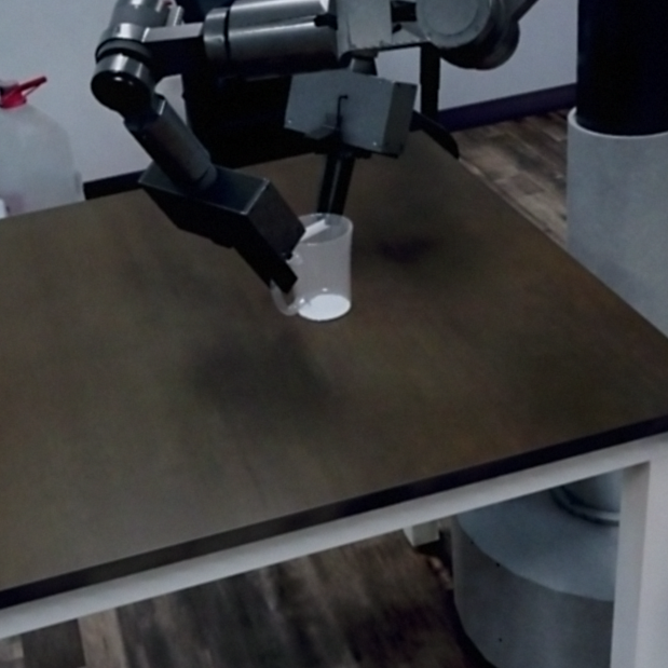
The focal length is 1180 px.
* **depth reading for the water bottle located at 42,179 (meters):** 3.15
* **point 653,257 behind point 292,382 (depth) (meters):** 0.31
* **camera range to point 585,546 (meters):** 1.73
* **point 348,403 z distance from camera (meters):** 1.21
